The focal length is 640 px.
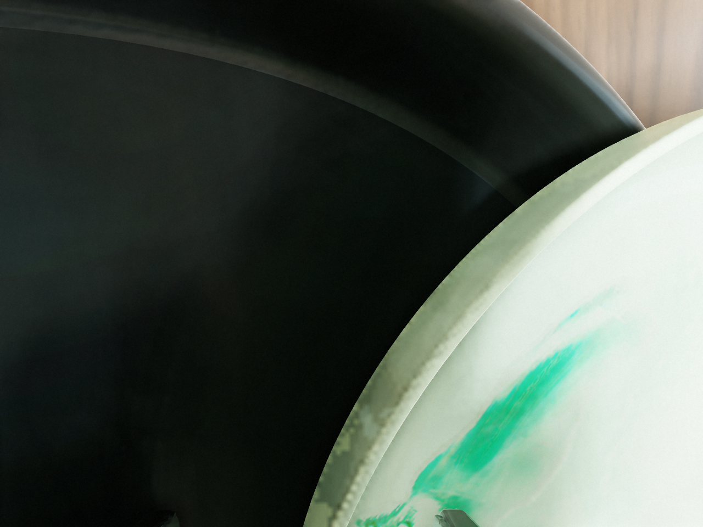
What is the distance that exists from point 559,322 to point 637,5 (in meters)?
0.08

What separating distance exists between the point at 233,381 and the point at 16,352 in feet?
0.10

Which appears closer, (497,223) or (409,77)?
(409,77)

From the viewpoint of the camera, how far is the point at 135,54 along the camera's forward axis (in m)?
0.08

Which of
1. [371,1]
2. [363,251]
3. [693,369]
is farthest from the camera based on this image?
[693,369]

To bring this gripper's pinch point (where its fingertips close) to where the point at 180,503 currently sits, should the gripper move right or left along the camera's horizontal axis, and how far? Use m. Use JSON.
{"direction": "left", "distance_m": 0.020}

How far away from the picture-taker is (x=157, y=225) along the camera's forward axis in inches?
3.45

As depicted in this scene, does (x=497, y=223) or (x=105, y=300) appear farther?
(x=497, y=223)

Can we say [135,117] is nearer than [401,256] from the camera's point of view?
Yes

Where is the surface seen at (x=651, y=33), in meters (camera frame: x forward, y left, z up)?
(0.150, -0.070, 0.054)

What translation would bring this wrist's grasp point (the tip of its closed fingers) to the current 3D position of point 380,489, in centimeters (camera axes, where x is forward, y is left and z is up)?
(1.8, -1.1, 0.2)

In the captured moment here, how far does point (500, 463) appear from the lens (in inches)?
4.72

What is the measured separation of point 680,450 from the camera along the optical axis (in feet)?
0.47

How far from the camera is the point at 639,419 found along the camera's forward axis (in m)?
0.13

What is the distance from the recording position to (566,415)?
123 millimetres

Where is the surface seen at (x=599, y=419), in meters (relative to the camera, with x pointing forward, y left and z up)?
(0.128, -0.050, -0.031)

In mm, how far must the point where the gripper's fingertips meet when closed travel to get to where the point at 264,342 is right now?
31

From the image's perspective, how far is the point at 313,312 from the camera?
0.10 m

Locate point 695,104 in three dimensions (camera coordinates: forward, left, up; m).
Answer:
(0.168, -0.090, 0.042)

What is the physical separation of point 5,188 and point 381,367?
55 millimetres

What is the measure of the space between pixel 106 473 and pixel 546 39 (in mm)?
88

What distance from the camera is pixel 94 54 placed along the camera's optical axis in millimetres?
79

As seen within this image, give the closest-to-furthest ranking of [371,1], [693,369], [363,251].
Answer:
[371,1]
[363,251]
[693,369]

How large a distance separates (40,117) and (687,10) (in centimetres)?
15.1

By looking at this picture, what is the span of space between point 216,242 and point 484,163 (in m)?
0.06

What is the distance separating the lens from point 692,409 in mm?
140
